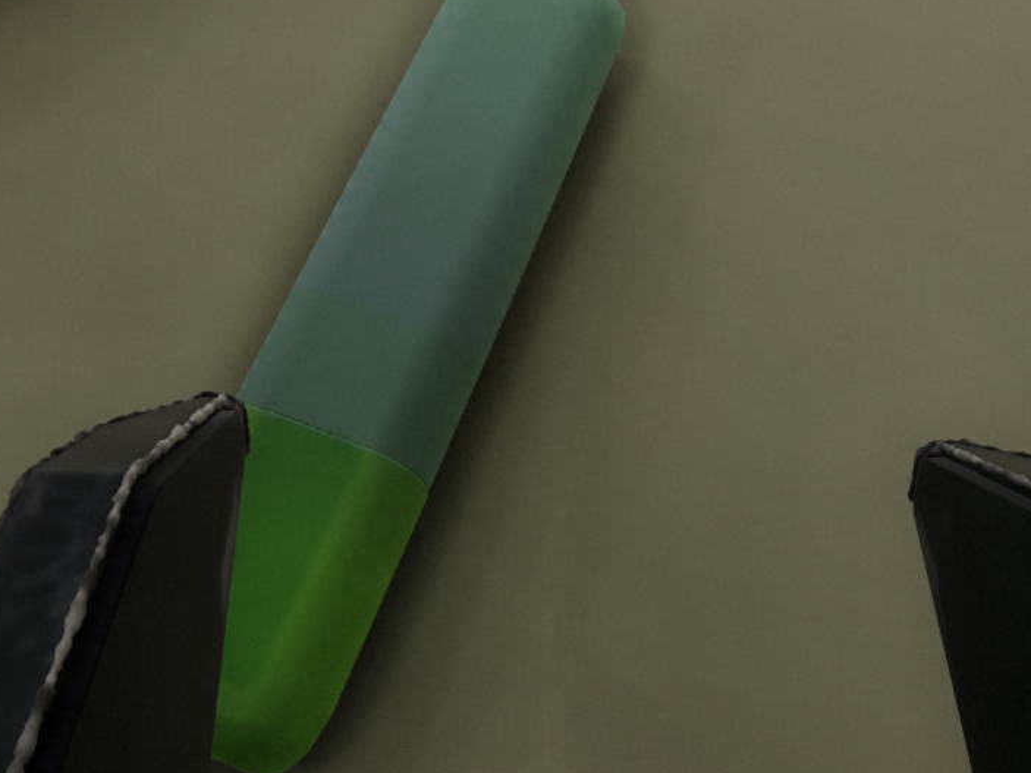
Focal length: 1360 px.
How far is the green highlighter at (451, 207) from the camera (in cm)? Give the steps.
True size ≈ 2.5 cm
Edges: (357, 163), (534, 247)
Size in the image = sqrt((534 - 357)^2 + (247 - 163)^2) = 196 px
Distance from the camera = focal length * true size / size in the image = 1360 * 2.5 / 196 = 17.3 cm
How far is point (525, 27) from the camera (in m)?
0.181
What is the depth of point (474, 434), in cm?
17.5
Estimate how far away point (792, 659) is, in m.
0.160
